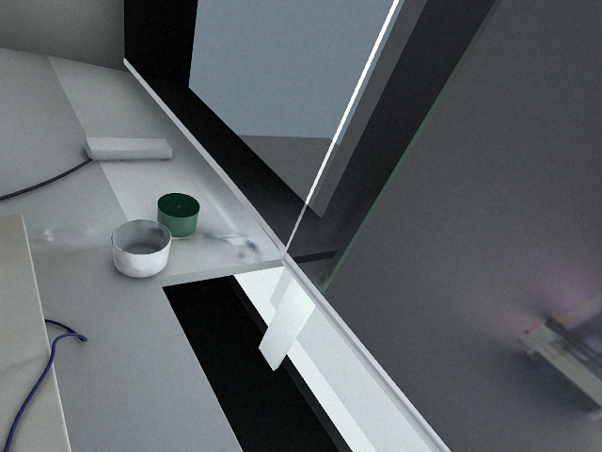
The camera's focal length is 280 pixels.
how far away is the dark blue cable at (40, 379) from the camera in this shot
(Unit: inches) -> 10.9
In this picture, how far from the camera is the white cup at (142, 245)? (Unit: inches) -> 21.3
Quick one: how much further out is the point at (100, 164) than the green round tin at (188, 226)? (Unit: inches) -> 3.7
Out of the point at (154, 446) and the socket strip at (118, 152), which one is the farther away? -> socket strip at (118, 152)
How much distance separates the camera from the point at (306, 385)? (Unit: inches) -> 43.6
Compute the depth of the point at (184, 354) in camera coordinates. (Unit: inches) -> 16.7
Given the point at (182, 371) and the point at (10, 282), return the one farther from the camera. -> point at (182, 371)
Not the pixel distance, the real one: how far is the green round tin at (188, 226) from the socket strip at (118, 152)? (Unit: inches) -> 12.1
